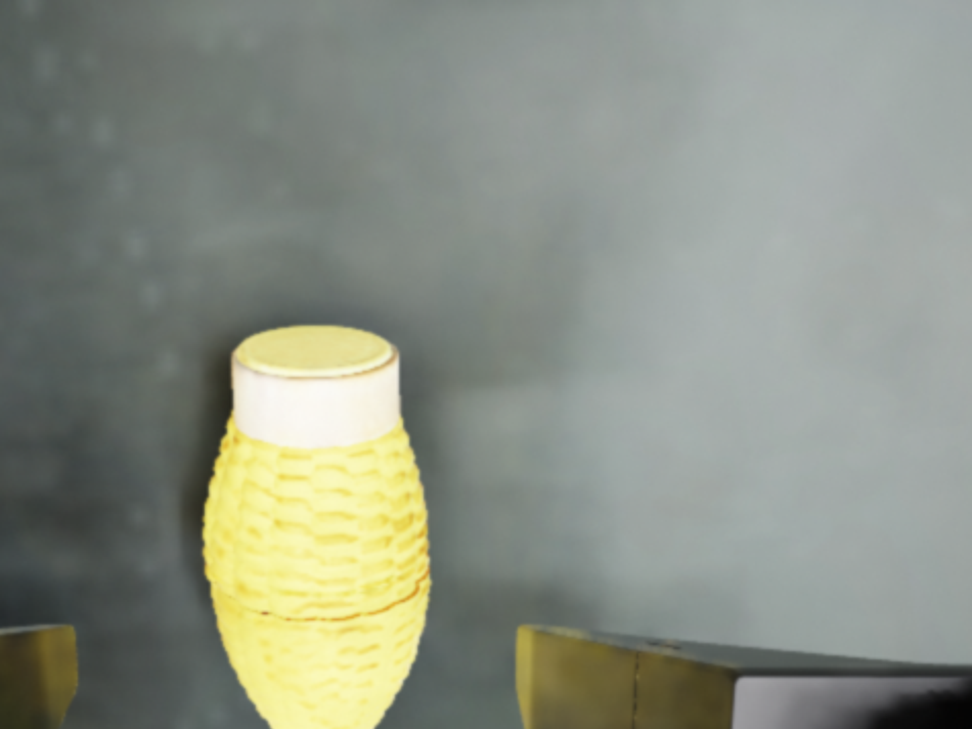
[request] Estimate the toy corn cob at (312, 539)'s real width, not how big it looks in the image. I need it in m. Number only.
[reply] 0.034
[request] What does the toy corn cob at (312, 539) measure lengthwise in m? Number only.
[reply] 0.048
